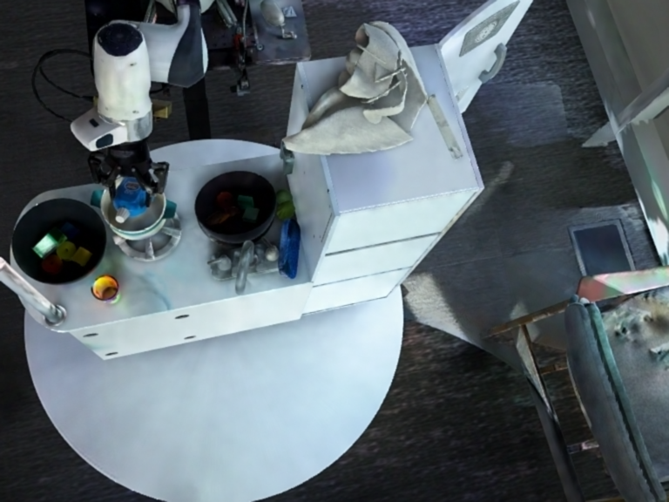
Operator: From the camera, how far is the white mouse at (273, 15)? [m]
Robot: Roughly 1.9 metres
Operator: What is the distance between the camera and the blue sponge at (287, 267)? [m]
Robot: Roughly 1.4 metres
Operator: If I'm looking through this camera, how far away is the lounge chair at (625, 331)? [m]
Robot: Roughly 2.3 metres
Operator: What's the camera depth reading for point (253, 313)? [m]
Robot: Roughly 1.6 metres
